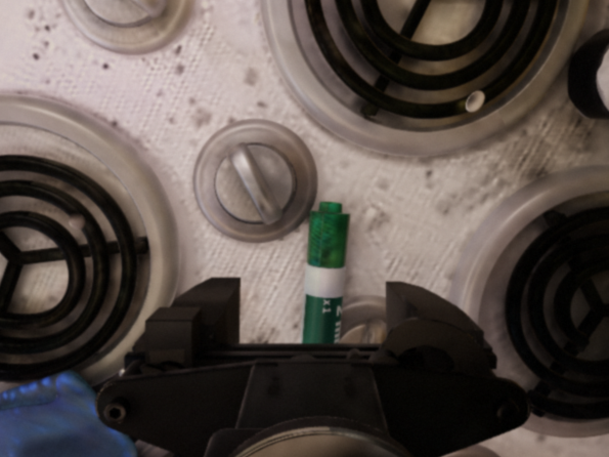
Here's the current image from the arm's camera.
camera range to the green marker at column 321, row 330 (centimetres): 23.2
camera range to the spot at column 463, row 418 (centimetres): 12.7
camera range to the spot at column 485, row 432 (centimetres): 12.8
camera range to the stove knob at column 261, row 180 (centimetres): 22.1
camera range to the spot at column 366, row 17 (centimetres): 21.2
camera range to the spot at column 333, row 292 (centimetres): 23.1
